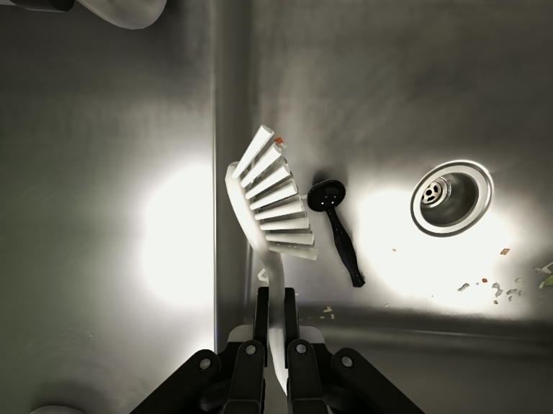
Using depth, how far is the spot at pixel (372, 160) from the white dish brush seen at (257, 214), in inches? approximately 11 in
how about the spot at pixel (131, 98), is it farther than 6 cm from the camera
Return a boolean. true
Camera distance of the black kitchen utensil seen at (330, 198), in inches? approximately 13 in
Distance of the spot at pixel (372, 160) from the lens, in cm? approximately 31 cm
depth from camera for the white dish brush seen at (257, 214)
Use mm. approximately 102 mm
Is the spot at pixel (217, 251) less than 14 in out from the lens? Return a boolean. true
